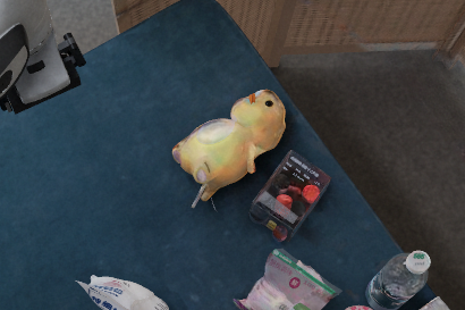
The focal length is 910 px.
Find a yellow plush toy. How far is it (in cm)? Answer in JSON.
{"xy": [225, 148], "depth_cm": 146.8}
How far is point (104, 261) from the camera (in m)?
1.535
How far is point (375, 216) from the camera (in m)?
1.536
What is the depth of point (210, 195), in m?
1.535
